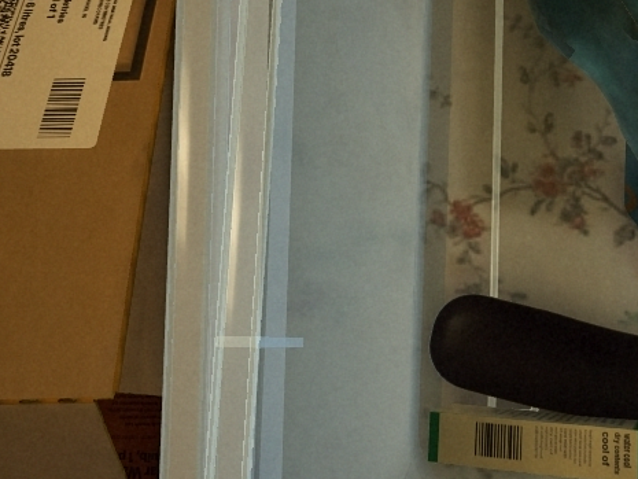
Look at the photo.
the black rounded slab located at column 494, row 341 → the point at column 523, row 420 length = 47mm
the black rounded slab located at column 494, row 341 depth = 394mm
the point at column 28, row 387 distance to camera = 270mm
estimated depth of the point at column 43, row 243 = 294mm
the point at column 564, row 17 z distance from camera = 250mm
the point at column 147, row 114 range from camera = 317mm
the point at column 523, row 420 z distance from camera = 361mm
